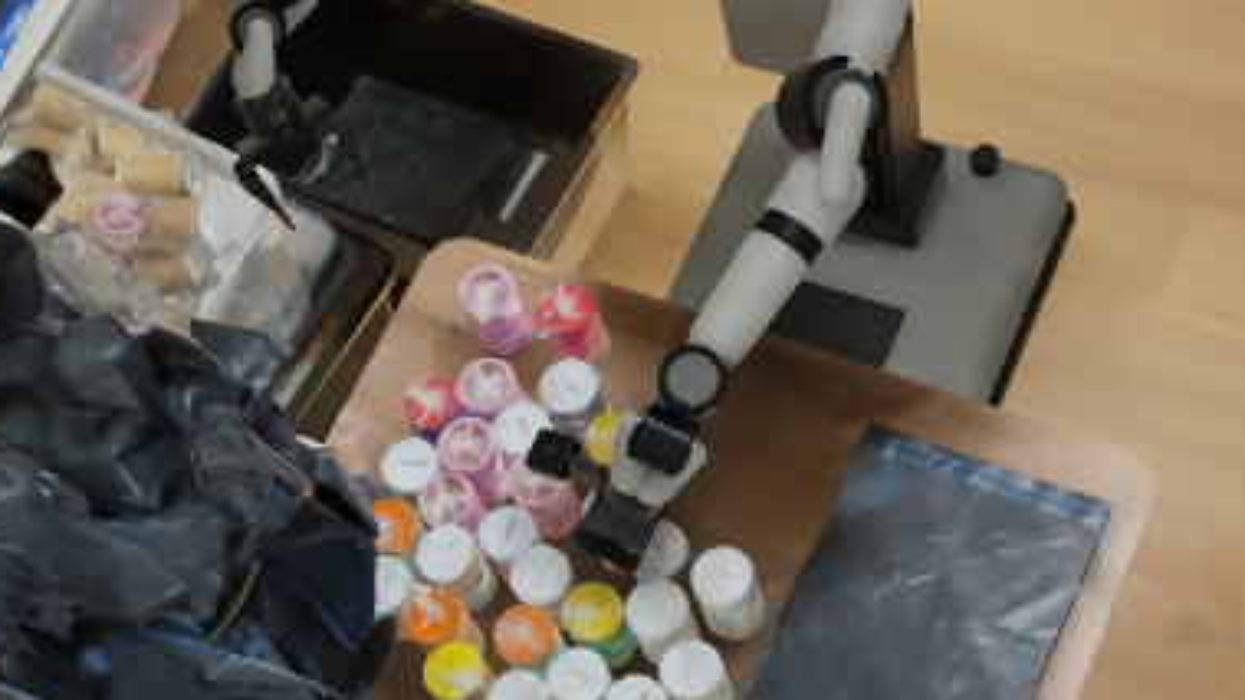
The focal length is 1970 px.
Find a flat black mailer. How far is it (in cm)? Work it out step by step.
Position in the image: (941, 632)
Edges: (791, 588), (1037, 687)
Span in the image = √((1037 - 791)² + (687 - 588)²) = 265 px
Real span ≈ 25.6 cm
Distance from the camera = focal length · real span / span in the image = 1970 · 25.6 / 265 = 190.3 cm
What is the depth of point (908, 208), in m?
2.665
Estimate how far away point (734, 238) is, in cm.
280.8
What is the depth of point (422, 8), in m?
3.058
